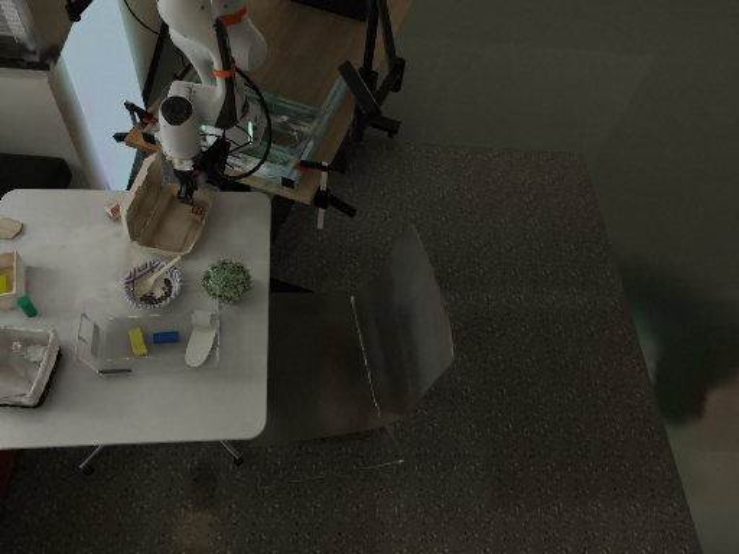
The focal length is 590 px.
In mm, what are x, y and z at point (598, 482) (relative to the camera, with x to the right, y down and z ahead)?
(840, 756, 2179)

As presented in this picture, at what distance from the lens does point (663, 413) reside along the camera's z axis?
92.83 inches

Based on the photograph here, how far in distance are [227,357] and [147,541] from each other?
0.848 metres

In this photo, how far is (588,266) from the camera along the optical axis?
271.9cm

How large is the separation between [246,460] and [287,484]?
6.77 inches

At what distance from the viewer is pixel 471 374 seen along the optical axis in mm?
2361

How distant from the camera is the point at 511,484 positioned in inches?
84.34

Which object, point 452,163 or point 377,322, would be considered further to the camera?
point 452,163

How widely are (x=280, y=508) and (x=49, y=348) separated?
994 millimetres

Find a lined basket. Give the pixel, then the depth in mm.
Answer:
[39, 336], 1414 mm

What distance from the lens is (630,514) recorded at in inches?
83.80

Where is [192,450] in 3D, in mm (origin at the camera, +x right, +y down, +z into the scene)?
(-622, 612, 2087)

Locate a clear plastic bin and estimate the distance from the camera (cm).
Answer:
(98, 346), 147.0 cm

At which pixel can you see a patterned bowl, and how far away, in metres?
(145,270), 1.595 metres

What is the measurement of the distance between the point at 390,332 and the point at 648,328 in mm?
1347

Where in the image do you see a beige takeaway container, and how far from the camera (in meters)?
(159,230), 1.694 meters

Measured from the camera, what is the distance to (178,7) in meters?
1.230

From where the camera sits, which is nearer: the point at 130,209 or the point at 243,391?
the point at 243,391

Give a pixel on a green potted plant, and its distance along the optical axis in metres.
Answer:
(222, 271), 1.517 metres

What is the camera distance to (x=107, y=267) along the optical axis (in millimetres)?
1612

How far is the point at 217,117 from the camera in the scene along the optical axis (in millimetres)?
1408
